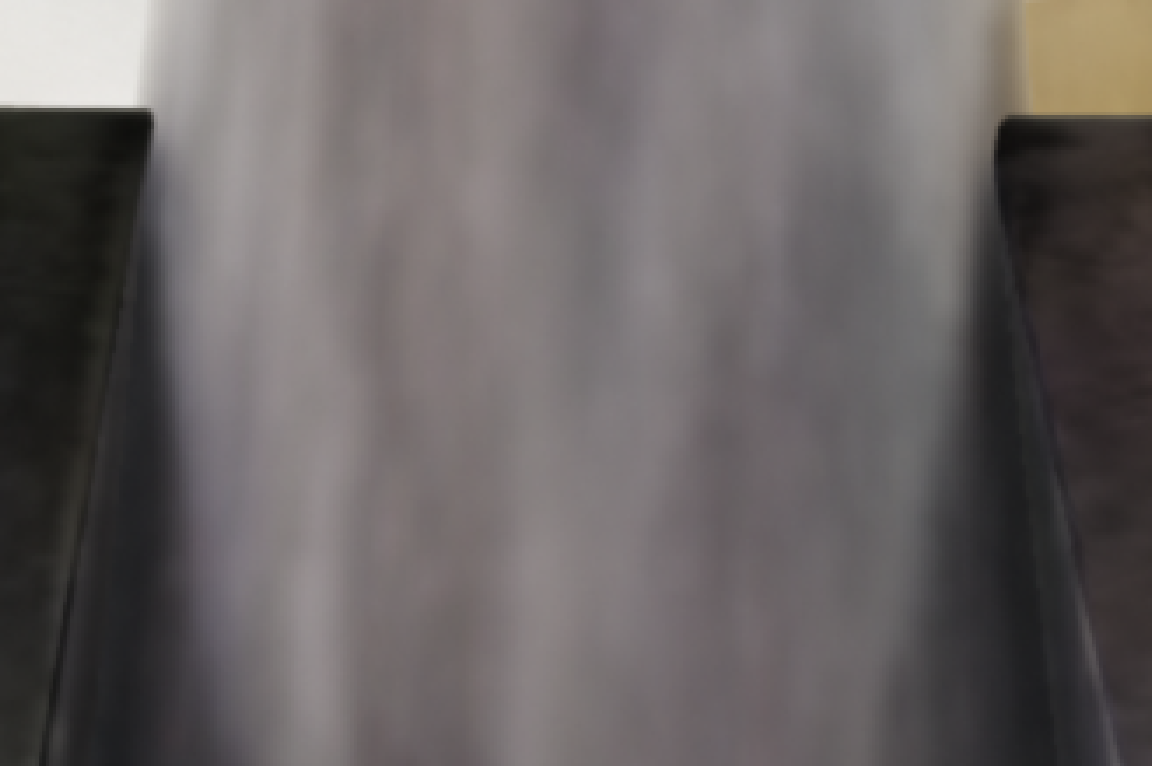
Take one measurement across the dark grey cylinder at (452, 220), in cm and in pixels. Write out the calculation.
Real span ≈ 2.4 cm
Edges: (143, 220), (997, 220)
Apparent span = 997 − 143 = 854 px
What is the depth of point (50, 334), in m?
0.084
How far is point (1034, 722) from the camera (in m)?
0.080
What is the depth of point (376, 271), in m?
0.081
